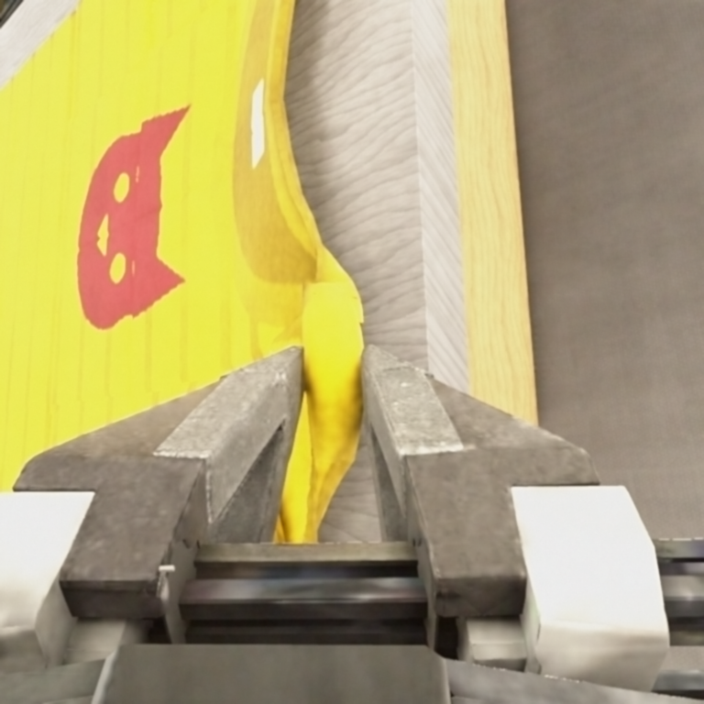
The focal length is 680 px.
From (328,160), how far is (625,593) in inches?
7.11

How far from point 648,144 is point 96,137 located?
25.5 cm

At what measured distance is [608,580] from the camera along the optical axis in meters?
0.073

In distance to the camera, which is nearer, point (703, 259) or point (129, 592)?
point (129, 592)

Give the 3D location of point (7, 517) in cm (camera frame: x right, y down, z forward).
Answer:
(-4.2, 2.0, 8.3)

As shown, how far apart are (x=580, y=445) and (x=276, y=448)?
15.5 centimetres

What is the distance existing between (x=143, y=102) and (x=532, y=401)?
21.8 cm

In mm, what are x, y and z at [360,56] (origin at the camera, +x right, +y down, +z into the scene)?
(3, -96, 220)

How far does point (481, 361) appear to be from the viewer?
24.5 centimetres

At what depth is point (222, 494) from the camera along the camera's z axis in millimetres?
99

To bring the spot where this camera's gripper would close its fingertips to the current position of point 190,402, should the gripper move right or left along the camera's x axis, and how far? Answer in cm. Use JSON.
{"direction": "left", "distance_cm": 2.3}

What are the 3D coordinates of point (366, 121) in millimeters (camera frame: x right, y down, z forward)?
(4, -73, 215)

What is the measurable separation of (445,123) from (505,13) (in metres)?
0.131

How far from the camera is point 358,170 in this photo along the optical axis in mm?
214

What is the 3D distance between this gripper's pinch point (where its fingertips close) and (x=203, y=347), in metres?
0.099

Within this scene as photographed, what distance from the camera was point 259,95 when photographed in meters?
0.223

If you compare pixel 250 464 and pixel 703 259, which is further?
pixel 703 259

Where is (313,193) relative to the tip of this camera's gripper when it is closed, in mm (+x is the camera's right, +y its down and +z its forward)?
(-8, -55, 62)

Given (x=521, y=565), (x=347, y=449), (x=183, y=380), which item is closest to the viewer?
(x=521, y=565)

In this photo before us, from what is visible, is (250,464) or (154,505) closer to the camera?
(154,505)

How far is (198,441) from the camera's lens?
97 mm

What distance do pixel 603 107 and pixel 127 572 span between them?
259mm

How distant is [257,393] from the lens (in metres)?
0.122

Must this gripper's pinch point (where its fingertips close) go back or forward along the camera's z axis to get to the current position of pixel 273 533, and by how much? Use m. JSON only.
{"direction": "back", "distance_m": 0.030}

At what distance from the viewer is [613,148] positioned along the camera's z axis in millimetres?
262

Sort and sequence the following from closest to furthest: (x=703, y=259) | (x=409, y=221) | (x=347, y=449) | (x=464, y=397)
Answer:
(x=464, y=397) → (x=347, y=449) → (x=409, y=221) → (x=703, y=259)

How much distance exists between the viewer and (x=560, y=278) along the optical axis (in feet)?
0.888
